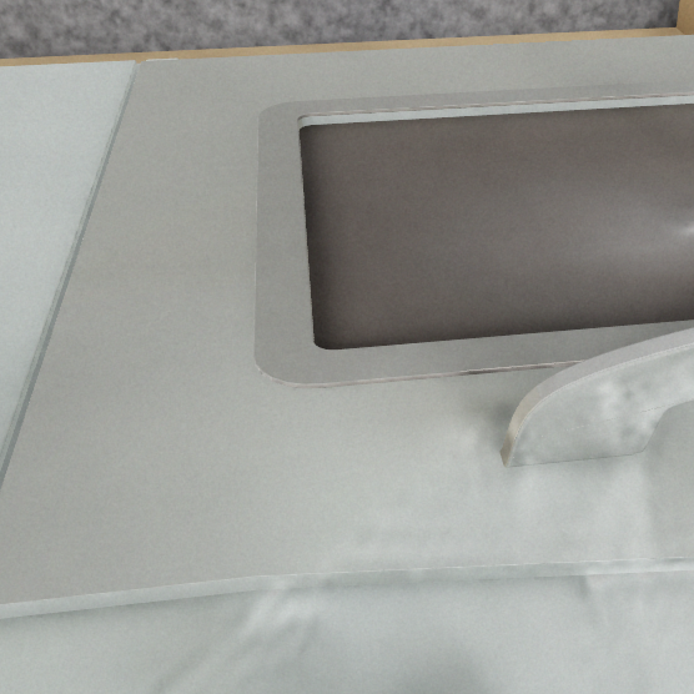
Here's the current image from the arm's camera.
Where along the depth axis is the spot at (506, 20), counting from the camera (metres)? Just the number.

0.631

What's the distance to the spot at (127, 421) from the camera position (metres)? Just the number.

0.208

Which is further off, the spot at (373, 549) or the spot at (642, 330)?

spot at (642, 330)

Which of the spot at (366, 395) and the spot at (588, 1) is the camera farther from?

spot at (588, 1)

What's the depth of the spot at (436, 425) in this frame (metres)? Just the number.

0.200

